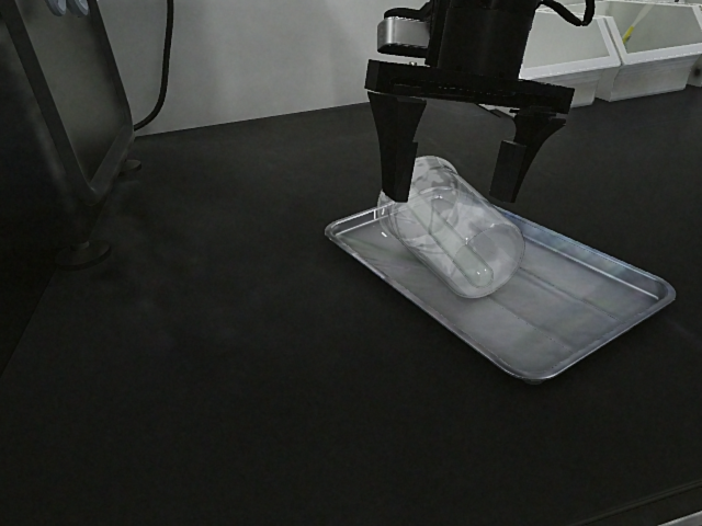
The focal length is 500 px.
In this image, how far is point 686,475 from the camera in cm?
23.4

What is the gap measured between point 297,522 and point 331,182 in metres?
0.406

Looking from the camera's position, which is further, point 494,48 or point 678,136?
point 678,136

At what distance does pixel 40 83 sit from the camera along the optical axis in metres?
0.359

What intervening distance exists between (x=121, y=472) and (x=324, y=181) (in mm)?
390

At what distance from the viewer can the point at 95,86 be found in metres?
0.524

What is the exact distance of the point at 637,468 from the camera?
0.783 feet

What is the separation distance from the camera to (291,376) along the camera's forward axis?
31.1 centimetres

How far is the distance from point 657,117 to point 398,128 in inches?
20.95

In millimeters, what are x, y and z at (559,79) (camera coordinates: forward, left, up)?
(706, -298, 262)

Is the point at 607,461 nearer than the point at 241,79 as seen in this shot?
Yes

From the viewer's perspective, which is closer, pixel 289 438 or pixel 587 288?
pixel 289 438

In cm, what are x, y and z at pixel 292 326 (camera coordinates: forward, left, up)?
(35.4, 4.2, -4.5)

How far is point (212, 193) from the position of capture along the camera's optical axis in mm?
577

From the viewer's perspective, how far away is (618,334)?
0.301 metres

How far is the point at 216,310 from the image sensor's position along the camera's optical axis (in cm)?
37.8

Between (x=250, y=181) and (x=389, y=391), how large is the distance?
0.381m
